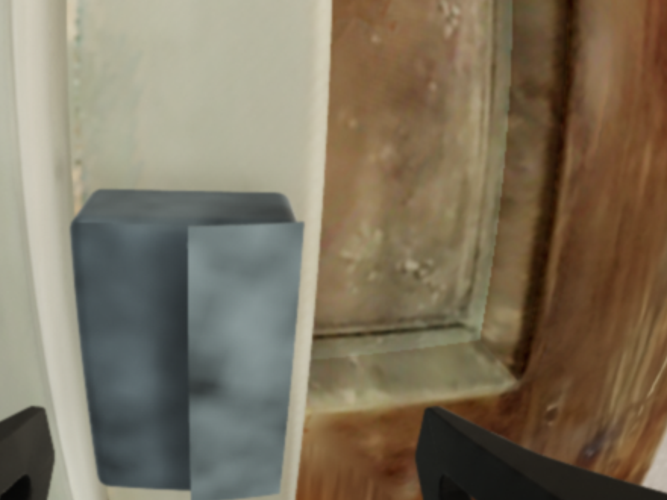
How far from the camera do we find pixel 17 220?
0.441 ft

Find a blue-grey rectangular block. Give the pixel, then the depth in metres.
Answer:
[147, 284], 0.122 metres

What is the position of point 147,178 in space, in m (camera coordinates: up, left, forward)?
(0.018, 0.047, 0.139)

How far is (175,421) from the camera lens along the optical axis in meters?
0.138

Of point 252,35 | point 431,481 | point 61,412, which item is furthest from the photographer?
point 61,412

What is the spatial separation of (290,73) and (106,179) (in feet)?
0.177

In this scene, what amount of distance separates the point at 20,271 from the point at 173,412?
0.188 feet

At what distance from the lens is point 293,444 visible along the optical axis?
18.1 cm

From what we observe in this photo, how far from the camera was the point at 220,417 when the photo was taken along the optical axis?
0.444 feet

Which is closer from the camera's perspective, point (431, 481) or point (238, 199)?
point (431, 481)

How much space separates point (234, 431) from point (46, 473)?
0.051m

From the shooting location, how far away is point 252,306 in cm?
12.6

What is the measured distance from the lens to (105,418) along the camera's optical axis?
0.440 feet

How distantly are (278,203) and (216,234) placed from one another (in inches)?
0.91

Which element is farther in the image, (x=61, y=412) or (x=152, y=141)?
(x=61, y=412)

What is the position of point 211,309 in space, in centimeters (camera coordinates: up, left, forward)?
(-1.3, 2.6, 12.3)

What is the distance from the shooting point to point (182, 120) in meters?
0.135

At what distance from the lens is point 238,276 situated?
0.122 metres
